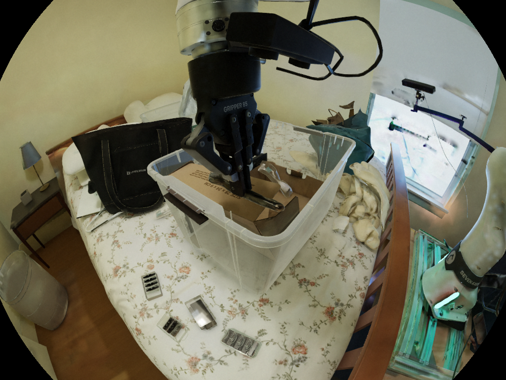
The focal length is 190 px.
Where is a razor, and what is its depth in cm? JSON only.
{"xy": [254, 197], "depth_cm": 23.8}
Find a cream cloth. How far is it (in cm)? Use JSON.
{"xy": [355, 202], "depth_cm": 61.4}
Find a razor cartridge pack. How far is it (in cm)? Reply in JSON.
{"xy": [157, 285], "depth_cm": 40.0}
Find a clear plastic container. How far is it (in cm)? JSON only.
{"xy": [308, 156], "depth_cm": 69.0}
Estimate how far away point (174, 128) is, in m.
0.669
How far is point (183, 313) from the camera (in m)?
0.357
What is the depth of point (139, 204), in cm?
65.4
